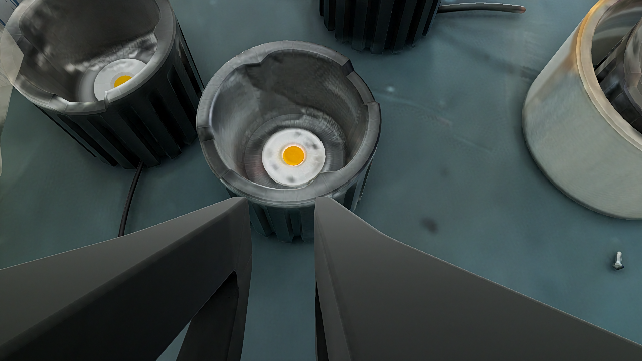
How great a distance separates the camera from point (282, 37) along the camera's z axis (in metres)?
0.228

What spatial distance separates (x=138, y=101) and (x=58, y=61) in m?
0.052

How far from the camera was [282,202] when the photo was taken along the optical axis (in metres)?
0.138

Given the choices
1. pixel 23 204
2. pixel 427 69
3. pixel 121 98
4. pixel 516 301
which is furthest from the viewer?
pixel 427 69

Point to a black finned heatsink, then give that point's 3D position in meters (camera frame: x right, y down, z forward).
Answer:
(257, 149), at (-0.026, -0.012, 0.182)

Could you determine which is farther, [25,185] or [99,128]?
[25,185]

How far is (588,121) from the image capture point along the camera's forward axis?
0.538 ft

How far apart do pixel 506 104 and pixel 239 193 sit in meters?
0.142

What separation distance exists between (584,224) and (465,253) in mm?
54

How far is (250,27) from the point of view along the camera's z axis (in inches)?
9.05

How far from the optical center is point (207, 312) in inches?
2.75

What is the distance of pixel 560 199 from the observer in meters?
0.198

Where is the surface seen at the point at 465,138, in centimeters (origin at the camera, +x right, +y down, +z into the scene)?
(6.7, -1.9, 20.8)

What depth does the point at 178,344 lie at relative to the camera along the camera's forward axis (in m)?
0.175

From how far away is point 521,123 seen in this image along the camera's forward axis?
211mm

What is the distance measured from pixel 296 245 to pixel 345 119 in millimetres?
57

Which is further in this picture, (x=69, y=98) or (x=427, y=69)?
(x=427, y=69)

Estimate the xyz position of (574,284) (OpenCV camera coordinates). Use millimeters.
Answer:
(104, 42, 185)
